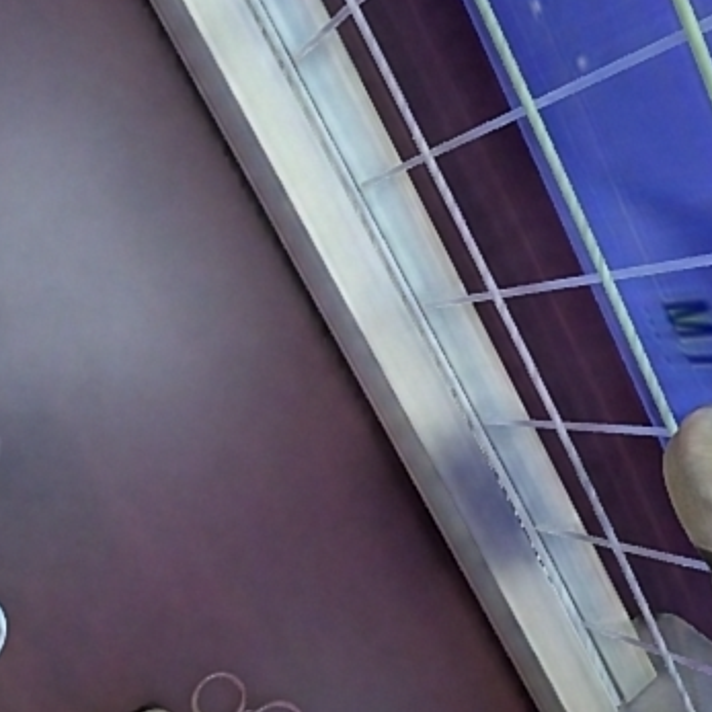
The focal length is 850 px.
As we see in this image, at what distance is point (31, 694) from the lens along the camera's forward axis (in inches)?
11.29

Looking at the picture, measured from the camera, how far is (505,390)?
345 millimetres

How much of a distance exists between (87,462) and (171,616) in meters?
0.068

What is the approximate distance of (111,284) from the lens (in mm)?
306

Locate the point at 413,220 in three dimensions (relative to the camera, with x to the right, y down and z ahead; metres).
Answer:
(0.020, -0.050, 0.329)

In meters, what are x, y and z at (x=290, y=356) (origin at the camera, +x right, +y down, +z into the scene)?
(-0.027, 0.000, 0.338)

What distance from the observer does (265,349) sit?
334mm

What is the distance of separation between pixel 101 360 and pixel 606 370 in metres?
0.234

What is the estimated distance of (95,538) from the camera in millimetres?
300

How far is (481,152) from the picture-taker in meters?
0.382

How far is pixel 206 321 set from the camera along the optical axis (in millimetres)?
323

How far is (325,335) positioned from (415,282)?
0.043 m

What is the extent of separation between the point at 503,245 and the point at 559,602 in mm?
154

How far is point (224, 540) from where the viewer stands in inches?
12.72

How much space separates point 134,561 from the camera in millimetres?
306

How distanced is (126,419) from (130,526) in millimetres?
40

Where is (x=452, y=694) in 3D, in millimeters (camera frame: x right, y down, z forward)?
(42, 149, 369)
